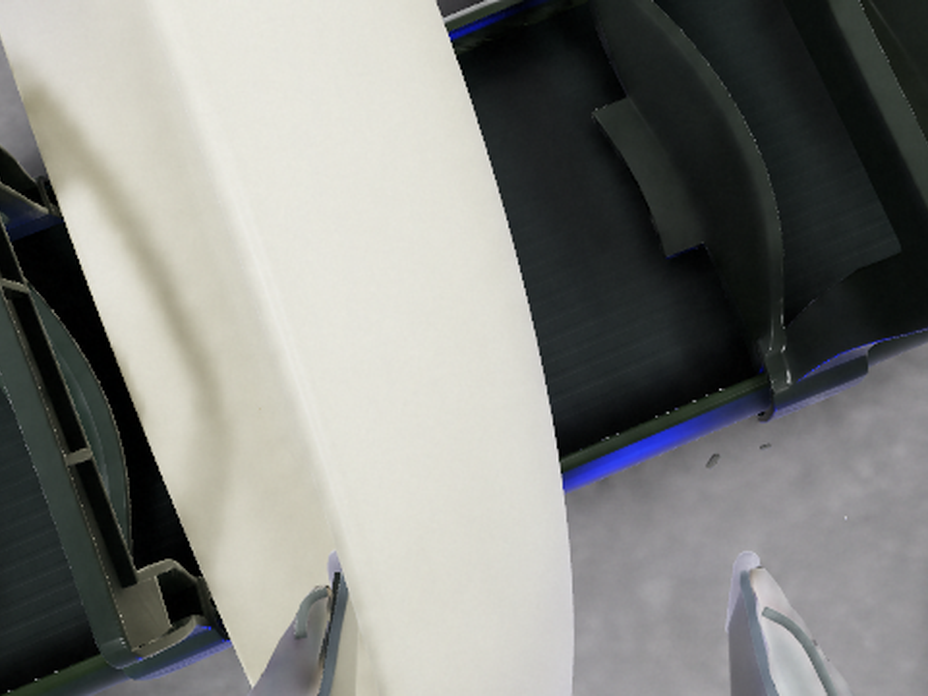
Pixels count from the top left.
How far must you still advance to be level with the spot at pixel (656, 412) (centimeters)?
About 9.8 centimeters.
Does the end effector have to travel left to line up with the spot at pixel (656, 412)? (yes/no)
No
